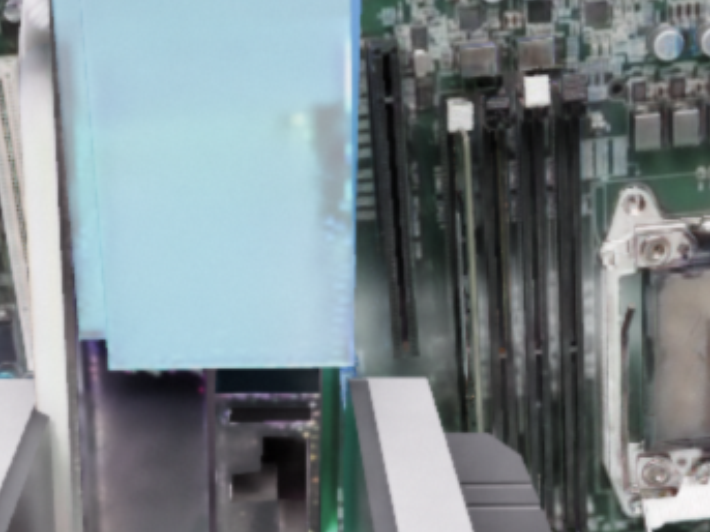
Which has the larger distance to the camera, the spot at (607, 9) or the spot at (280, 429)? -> spot at (607, 9)
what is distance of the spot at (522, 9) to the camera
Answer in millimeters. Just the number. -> 446
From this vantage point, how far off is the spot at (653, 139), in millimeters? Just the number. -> 453
